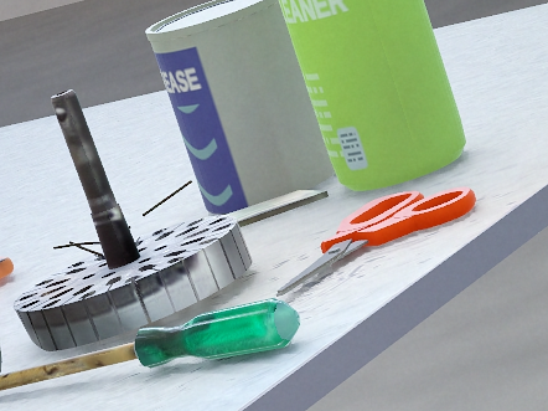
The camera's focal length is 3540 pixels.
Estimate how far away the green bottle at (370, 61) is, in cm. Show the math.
Physical size ≈ 8.1 cm
Edge pixels: (305, 82), (436, 40)
Size in the image = √((436 - 305)² + (82 - 40)²) = 138 px
Depth = focal length · physical size / size in the image = 3540 · 8.1 / 138 = 207.8 cm
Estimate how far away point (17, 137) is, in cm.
276.1
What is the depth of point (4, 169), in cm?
262.4
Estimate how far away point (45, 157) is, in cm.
261.8
